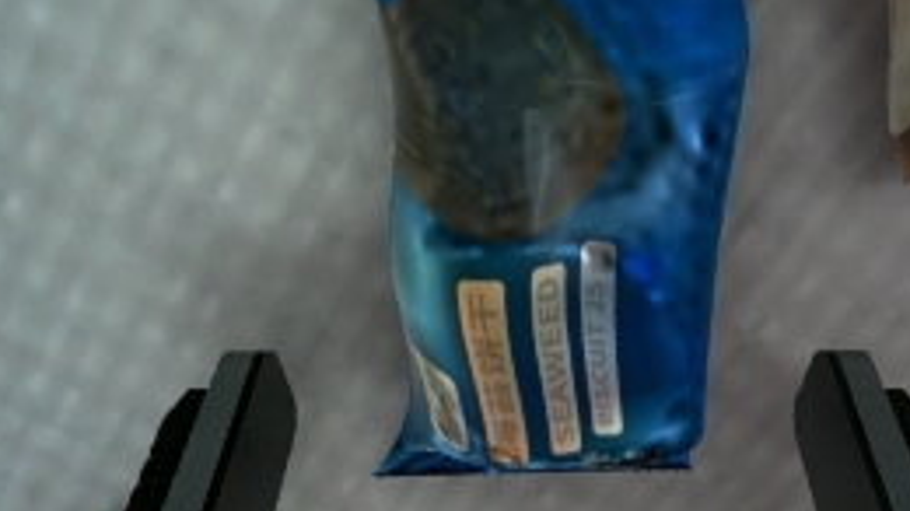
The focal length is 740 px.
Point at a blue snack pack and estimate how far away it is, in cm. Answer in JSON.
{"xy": [589, 278], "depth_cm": 11.0}
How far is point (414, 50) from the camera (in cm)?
11.0
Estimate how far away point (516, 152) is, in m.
0.104
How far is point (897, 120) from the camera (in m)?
0.115
